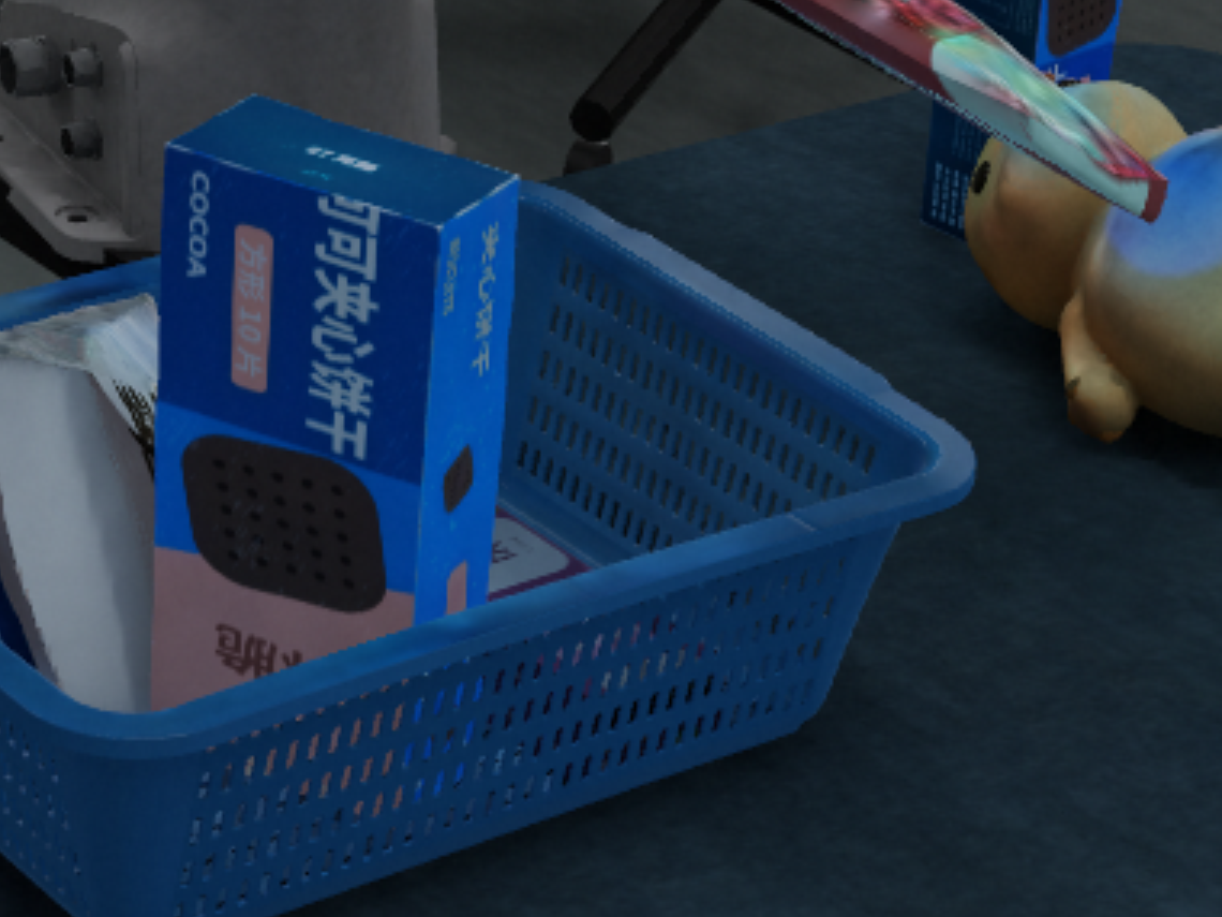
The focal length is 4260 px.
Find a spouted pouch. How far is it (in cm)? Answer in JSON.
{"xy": [876, 27], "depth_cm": 120.2}
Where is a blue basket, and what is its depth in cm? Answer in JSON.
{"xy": [139, 809], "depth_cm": 120.8}
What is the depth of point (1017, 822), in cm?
137.3
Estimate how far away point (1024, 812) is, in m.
1.38
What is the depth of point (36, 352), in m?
1.33
